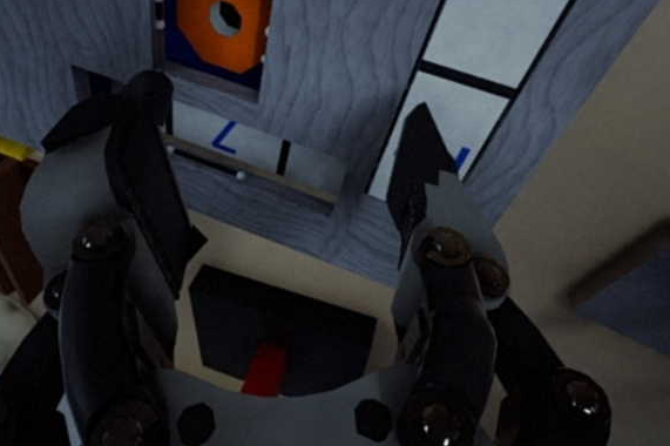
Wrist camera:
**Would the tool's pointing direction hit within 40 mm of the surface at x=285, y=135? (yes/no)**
Yes.

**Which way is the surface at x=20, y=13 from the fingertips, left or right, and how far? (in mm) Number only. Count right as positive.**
-104

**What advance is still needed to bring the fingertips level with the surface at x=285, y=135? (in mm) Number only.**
19

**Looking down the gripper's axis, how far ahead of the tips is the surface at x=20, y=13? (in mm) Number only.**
62

